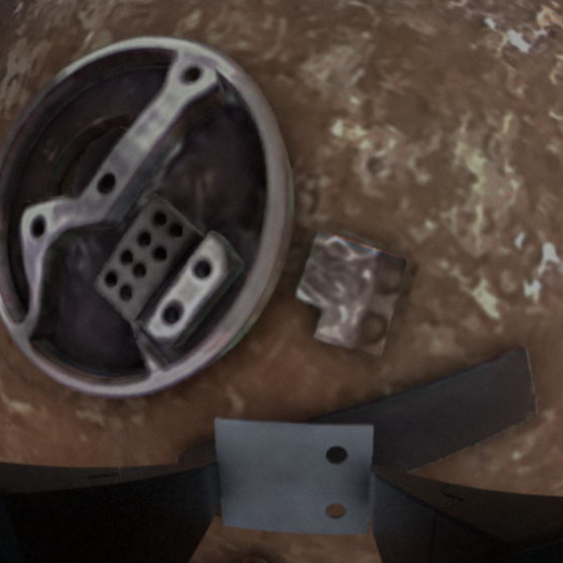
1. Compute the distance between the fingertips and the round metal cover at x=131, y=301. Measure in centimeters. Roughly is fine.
Distance from the fingertips to the round metal cover: 8cm.
